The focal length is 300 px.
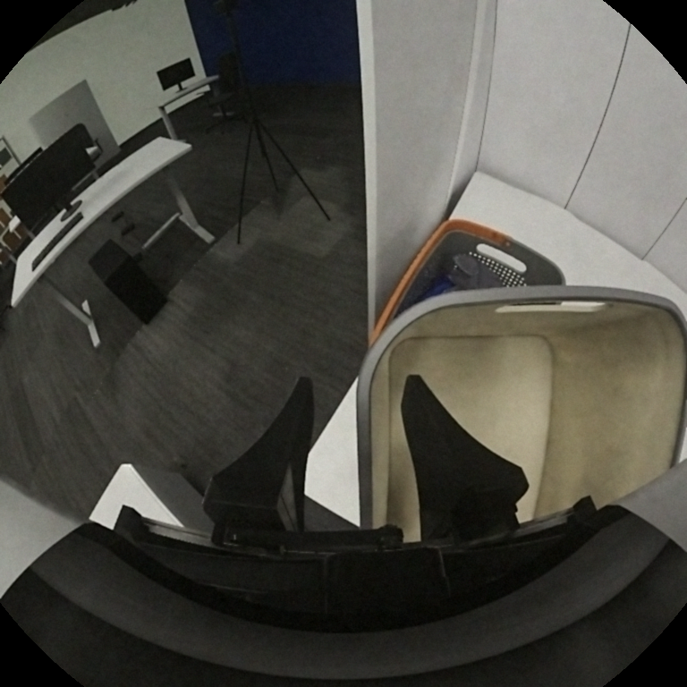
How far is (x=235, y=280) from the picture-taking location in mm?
1717

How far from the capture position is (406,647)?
11 mm

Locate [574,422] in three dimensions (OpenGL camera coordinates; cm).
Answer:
(26.0, -8.9, -25.5)

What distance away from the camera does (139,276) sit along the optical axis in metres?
1.408

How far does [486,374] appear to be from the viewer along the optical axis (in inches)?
12.82

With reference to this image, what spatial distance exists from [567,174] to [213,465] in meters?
1.885

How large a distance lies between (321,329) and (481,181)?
1017 mm

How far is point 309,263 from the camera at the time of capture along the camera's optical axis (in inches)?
68.04

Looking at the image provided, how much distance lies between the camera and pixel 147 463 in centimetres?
121.9

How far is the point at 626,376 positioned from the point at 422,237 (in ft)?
2.068

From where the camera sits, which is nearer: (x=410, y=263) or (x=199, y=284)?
(x=410, y=263)

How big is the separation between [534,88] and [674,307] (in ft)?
3.179

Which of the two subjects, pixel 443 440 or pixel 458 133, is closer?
pixel 443 440

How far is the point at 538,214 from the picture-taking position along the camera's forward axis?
0.798 m

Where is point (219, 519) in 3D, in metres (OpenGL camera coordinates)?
(-0.036, -0.050, -0.070)

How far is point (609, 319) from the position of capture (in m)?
0.169

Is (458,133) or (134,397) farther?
(134,397)
